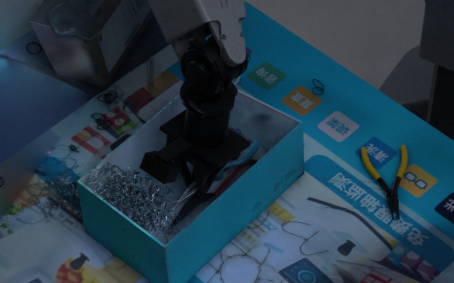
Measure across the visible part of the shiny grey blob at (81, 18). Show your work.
True size ≈ 7.6 cm
Edges: (49, 12), (101, 23)
Apparent size = √((101 − 49)² + (23 − 12)²) = 53 px
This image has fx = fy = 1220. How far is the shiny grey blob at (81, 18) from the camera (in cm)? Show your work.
Distance = focal length × true size ÷ apparent size = 1220 × 7.6 ÷ 53 = 174.9 cm
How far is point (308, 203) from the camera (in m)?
1.682
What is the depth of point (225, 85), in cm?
150.6
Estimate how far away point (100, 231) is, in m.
1.620
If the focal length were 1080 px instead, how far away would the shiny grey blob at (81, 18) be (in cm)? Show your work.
Distance = focal length × true size ÷ apparent size = 1080 × 7.6 ÷ 53 = 154.9 cm
